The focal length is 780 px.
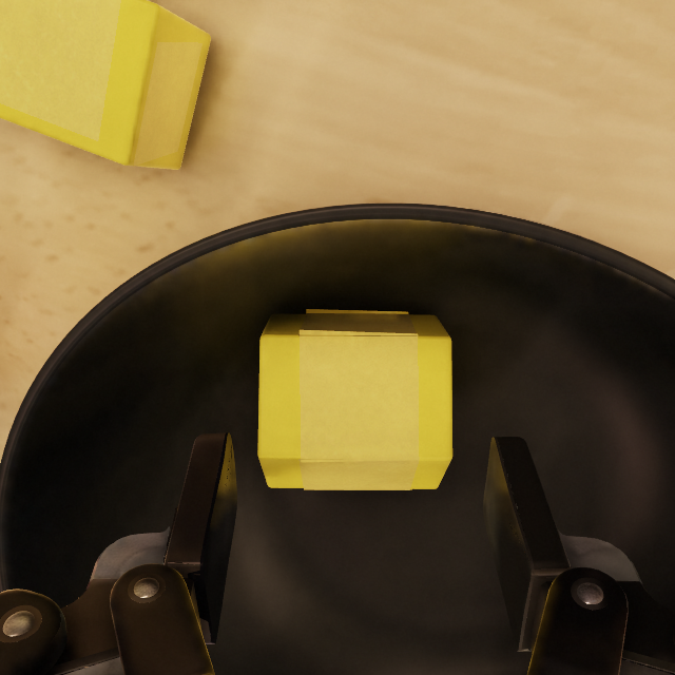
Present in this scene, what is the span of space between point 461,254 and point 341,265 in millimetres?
27

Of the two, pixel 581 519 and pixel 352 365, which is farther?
pixel 581 519

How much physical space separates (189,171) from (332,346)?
66mm

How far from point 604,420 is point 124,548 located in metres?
0.115

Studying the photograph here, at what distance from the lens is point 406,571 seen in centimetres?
21.7

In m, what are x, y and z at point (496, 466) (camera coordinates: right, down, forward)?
(0.032, 0.026, 0.158)

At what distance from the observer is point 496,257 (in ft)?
0.535

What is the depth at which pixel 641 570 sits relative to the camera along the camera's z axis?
0.195 m

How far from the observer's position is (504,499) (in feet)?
0.492

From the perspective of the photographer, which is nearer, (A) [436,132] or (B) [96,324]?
(B) [96,324]

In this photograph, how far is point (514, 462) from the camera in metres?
0.153

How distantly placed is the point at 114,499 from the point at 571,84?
14.3 centimetres

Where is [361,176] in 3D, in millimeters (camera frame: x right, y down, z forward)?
(6, -38, 186)

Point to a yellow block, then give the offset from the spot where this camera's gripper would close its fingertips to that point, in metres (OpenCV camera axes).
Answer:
[377,399], offset (0.003, -0.014, -0.012)

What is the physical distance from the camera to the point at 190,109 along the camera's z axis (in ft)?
0.607

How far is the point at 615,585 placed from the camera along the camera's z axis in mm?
123

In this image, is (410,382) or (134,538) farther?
(410,382)

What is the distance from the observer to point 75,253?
0.209m
